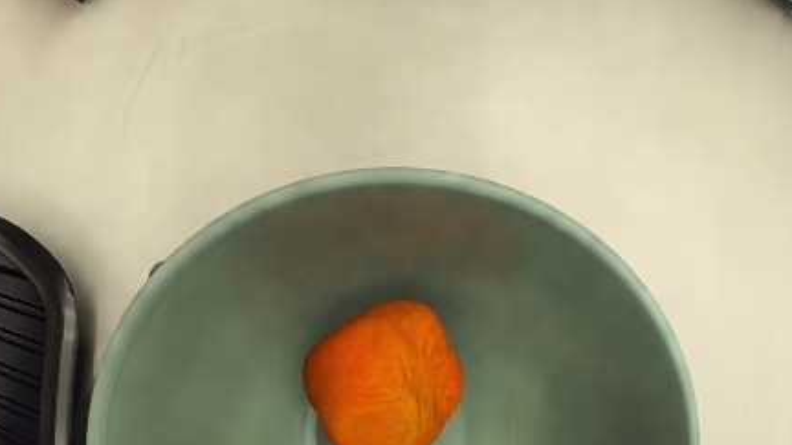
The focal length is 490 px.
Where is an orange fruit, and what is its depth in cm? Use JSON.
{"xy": [385, 359], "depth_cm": 13.8}
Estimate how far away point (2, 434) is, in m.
0.19
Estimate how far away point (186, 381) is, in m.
0.14
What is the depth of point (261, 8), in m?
0.21
